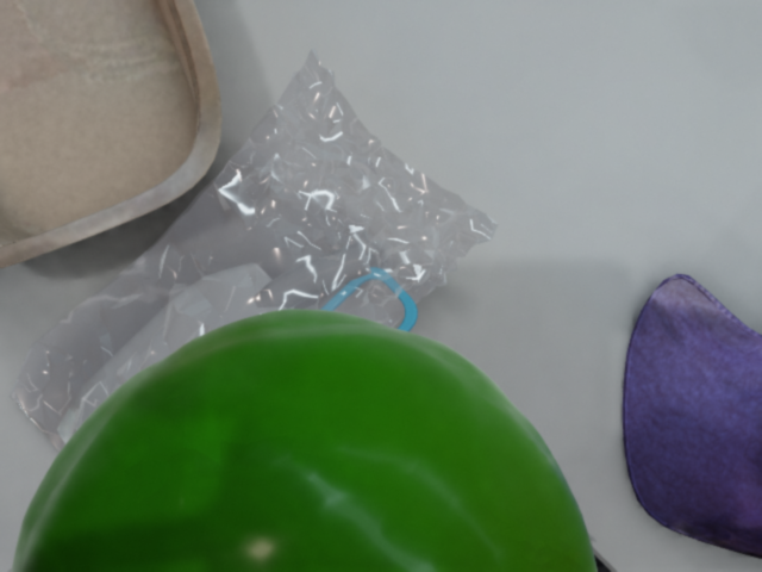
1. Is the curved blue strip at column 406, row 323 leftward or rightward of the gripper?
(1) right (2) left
(1) right
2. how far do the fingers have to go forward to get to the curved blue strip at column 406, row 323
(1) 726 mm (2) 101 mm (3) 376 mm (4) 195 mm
(2) 101 mm
